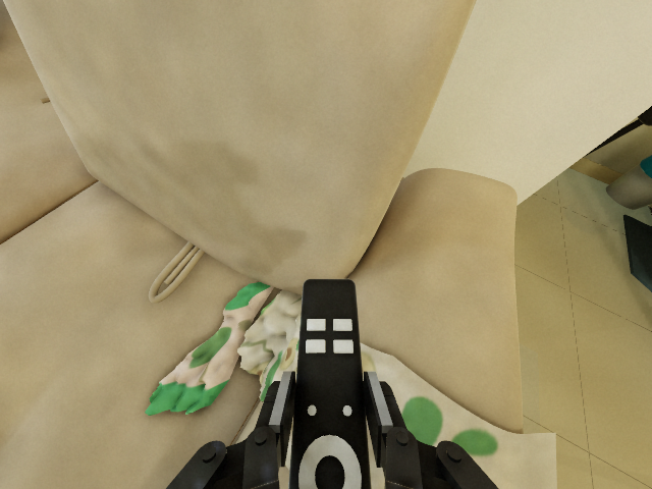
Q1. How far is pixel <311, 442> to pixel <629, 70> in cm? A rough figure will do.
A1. 83

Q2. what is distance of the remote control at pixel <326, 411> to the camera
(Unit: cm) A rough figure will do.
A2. 13

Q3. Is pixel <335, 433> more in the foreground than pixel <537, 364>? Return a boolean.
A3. True

